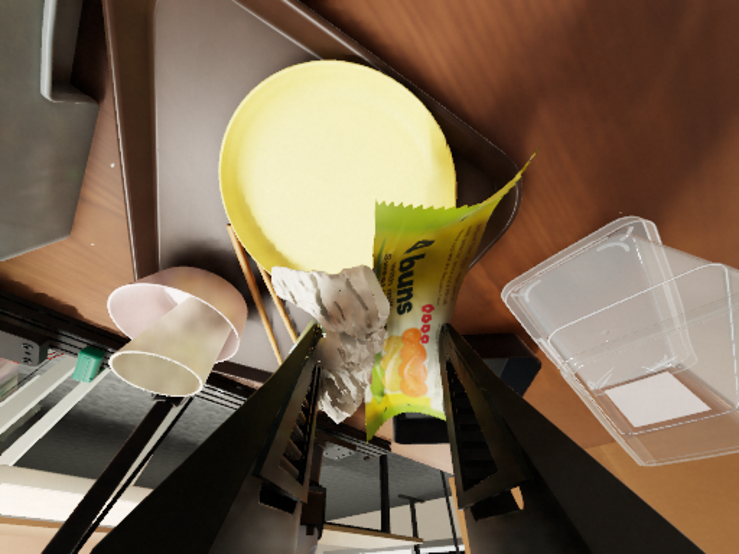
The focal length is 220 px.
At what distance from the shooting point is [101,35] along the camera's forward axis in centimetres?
14.2

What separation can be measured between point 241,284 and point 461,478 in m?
0.257

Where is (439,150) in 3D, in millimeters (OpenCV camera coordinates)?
(51, -92, 161)

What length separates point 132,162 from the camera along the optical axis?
0.557ft

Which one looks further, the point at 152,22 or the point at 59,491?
the point at 59,491

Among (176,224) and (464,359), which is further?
(176,224)

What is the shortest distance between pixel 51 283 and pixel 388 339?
1.355ft

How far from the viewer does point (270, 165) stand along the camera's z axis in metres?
0.178

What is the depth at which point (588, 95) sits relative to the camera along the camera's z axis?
0.157 meters

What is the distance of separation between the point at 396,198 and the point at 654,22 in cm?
18.5

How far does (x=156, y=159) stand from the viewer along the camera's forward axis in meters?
0.179

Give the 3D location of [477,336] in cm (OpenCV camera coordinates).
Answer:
(14.4, 8.0, 29.7)

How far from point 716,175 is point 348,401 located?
34.3 cm

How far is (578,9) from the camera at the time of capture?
0.439 feet

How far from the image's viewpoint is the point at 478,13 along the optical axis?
0.135m

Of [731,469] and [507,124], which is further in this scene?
[731,469]

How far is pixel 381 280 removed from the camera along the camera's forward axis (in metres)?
0.082
